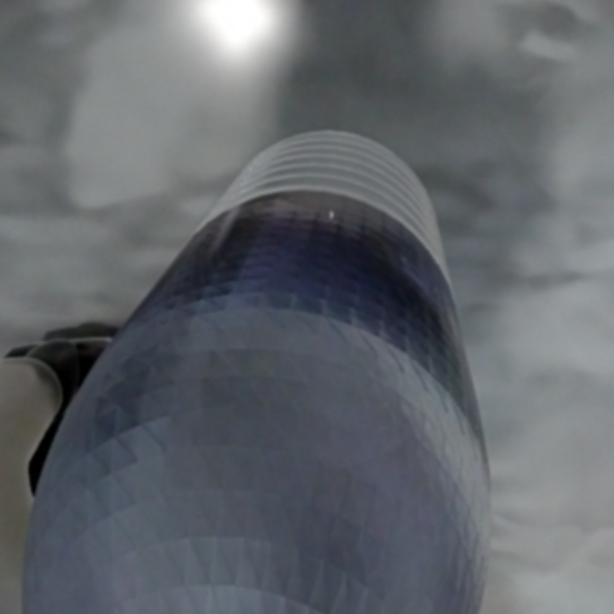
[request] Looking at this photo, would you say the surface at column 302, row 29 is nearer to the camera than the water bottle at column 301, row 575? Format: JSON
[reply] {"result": false}
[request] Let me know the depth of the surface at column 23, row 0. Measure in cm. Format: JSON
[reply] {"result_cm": 37.1}
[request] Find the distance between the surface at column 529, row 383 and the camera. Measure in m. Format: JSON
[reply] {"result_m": 0.411}
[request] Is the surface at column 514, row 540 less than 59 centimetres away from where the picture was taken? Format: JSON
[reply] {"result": true}
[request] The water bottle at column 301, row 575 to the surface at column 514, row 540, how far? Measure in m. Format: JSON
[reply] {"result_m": 0.385}
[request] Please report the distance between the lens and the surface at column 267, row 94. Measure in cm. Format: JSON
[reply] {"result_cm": 37.9}
